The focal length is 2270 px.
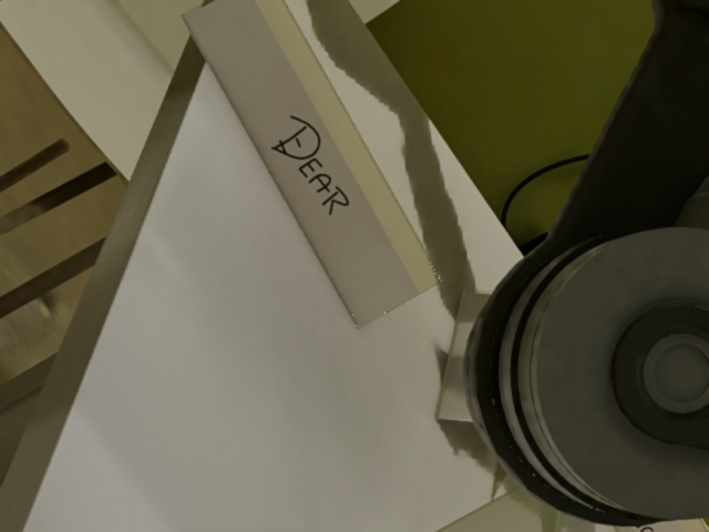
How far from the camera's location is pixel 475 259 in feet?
5.034

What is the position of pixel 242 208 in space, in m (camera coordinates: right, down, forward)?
(-0.058, -0.030, 1.177)

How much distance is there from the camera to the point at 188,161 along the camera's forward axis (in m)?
1.144

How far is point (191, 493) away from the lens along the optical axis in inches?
37.29

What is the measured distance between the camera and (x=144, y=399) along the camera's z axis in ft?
3.128

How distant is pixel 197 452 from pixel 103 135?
5.131 feet

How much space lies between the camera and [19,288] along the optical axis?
8.502 feet

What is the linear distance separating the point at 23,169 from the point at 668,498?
2.054 meters

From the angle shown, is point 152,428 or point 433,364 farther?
point 433,364

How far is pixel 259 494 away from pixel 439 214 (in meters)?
0.528

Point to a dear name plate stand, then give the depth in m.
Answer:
(294,120), 1.251 m

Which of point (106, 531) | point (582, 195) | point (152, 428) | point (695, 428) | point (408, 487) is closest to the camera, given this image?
point (695, 428)

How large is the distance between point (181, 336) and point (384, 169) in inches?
17.70

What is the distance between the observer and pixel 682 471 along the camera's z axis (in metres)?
0.568

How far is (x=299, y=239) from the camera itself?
1.233m

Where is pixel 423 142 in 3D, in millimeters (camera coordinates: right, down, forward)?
(48, -86, 1569)

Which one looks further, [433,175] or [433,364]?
[433,175]

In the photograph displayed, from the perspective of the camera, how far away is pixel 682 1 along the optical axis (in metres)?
0.636
